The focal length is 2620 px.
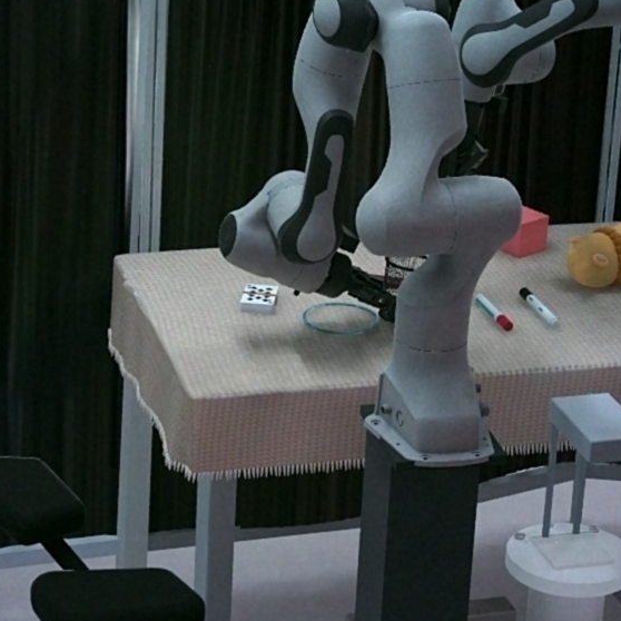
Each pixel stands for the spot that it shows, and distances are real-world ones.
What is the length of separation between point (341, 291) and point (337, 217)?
20.6cm

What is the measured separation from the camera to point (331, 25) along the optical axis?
151.15 inches

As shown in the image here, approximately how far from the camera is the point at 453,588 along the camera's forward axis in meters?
4.02

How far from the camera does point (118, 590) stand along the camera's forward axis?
401.1cm

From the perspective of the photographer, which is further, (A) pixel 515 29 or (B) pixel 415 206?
(A) pixel 515 29

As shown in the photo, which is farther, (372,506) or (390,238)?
(372,506)

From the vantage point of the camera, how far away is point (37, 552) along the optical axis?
188.90 inches

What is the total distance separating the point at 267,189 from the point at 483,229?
456mm

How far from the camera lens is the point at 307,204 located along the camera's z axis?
402.6 cm

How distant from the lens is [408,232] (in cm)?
377.0

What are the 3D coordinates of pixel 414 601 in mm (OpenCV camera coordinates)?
(159, 445, 4009)

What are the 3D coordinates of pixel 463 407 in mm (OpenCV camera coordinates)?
(225, 143, 3854)

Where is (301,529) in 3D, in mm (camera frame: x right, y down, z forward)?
(-18, 414, 4966)

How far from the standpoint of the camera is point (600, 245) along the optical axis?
177.48 inches

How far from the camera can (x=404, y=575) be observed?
13.082 ft

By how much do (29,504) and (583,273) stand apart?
3.521ft

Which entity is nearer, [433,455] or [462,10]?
[433,455]

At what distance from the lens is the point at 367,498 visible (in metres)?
4.05

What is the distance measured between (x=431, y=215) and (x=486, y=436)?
1.194 feet

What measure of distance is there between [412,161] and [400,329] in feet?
0.86

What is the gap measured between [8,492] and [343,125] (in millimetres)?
778
